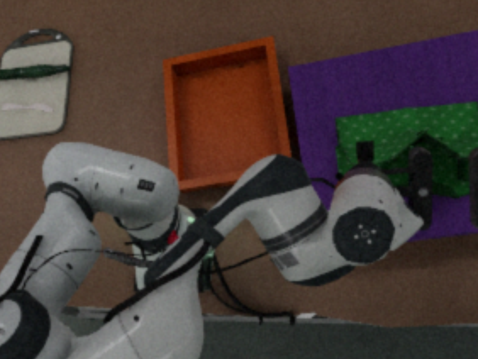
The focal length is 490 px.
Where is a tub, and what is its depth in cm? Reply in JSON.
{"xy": [219, 109], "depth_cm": 127.6}
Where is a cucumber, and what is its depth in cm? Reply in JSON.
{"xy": [12, 73], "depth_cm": 143.0}
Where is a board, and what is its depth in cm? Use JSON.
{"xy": [416, 77], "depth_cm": 109.3}
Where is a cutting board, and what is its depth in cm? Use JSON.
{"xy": [56, 85], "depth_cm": 141.5}
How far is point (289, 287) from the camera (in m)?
1.099
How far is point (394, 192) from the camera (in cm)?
67.1
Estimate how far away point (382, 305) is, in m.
1.044
